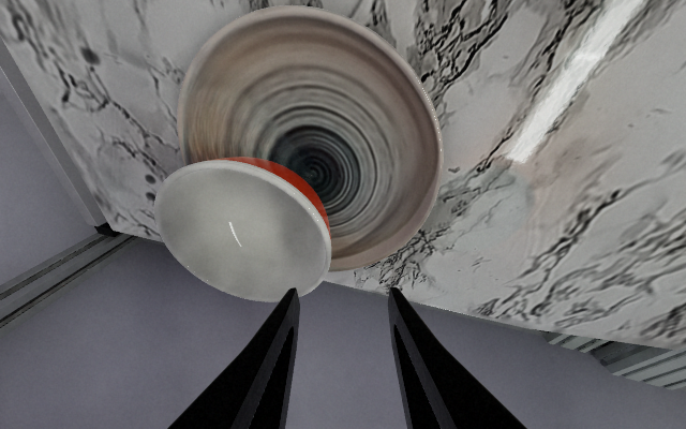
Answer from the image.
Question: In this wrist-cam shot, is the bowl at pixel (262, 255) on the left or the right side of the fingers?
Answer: left

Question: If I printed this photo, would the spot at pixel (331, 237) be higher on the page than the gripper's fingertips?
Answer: yes

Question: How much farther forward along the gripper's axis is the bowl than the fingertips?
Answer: approximately 7.9 cm

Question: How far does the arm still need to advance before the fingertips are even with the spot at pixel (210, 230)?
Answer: approximately 7.6 cm

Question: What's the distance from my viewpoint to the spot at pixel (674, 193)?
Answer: approximately 14.9 cm

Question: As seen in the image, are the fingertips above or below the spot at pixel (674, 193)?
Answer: below

